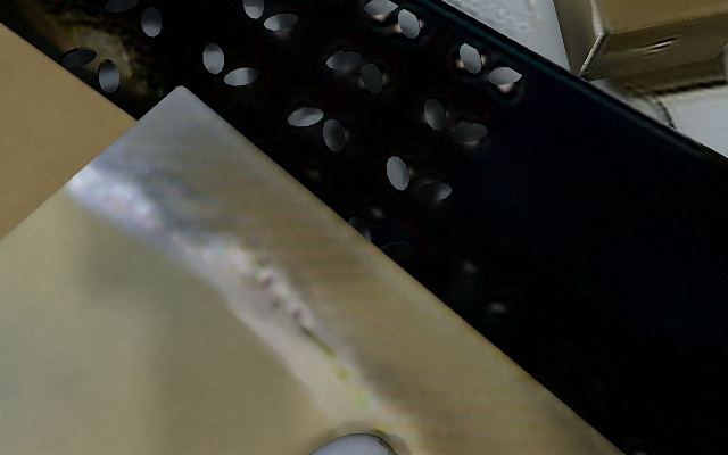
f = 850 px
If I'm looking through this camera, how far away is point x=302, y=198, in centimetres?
13.3 centimetres
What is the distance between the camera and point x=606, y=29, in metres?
0.541 metres
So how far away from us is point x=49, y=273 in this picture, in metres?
0.128 metres
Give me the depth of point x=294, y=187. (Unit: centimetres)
13.3 centimetres
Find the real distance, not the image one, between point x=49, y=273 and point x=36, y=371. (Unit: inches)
0.6 inches
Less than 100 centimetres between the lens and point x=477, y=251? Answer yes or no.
yes
